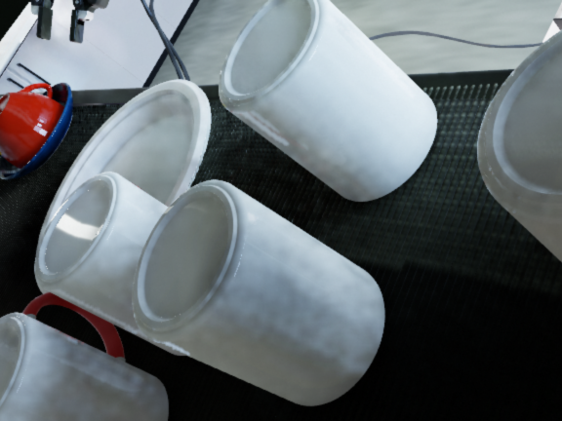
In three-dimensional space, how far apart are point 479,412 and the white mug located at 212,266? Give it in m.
0.133
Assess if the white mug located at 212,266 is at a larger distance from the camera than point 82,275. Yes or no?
no
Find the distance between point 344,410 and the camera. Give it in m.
0.367
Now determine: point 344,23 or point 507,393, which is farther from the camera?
point 344,23
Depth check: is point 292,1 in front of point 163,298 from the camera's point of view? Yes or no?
no
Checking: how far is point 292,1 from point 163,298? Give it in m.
0.175
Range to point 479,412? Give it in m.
0.316
